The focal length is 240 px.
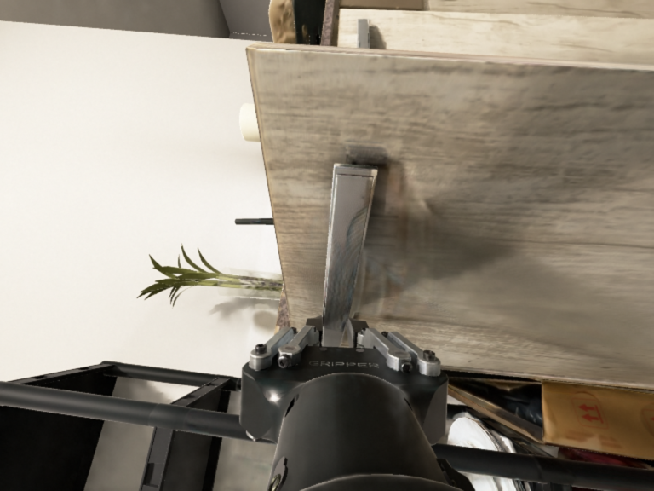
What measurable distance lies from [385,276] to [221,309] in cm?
68.0

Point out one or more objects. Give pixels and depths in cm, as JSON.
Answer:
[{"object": "clear glass vase", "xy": [237, 281], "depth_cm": 61.3}, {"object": "green plant stems", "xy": [197, 278], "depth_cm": 61.9}]

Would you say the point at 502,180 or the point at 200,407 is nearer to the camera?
the point at 502,180

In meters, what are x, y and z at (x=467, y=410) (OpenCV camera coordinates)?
(0.362, 0.423, 0.627)

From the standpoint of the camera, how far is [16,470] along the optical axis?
49.8 centimetres

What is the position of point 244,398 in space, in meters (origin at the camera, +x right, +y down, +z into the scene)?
(-0.035, 0.065, 0.104)

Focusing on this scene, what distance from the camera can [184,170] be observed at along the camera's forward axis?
872 millimetres

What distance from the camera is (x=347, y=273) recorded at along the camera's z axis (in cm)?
16.3

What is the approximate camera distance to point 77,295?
75.5 centimetres

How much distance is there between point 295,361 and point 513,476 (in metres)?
0.535

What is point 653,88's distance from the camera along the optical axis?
100 millimetres

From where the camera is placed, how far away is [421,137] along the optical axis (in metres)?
0.120

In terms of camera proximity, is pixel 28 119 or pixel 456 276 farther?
pixel 28 119

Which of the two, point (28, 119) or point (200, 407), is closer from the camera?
point (200, 407)

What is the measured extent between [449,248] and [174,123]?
3.634 feet

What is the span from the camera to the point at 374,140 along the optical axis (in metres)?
0.123

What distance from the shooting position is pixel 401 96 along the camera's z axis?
108 mm

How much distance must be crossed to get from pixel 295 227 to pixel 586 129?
157 millimetres
